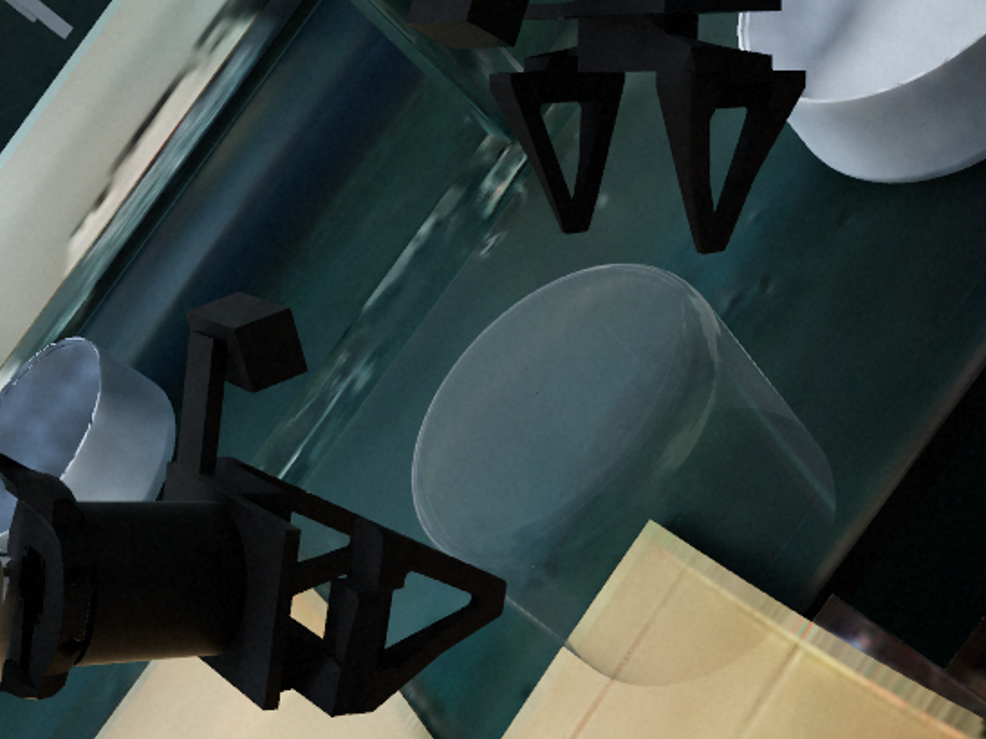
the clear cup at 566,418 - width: 0.19 m
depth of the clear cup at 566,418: 0.55 m
